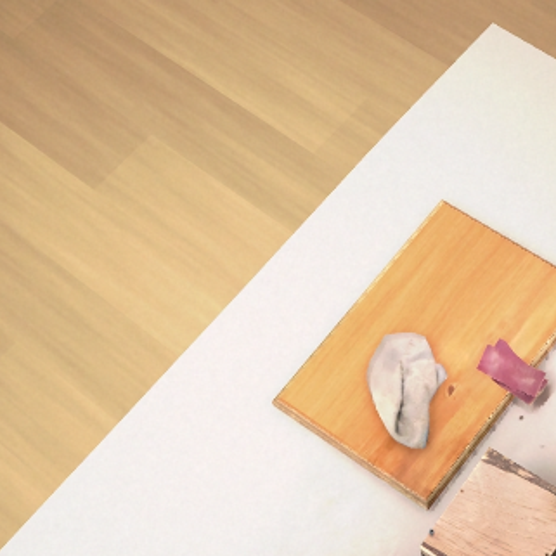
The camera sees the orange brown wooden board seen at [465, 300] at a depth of 2.01 m.
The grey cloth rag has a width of 0.10 m.
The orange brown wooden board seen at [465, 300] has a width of 0.29 m.
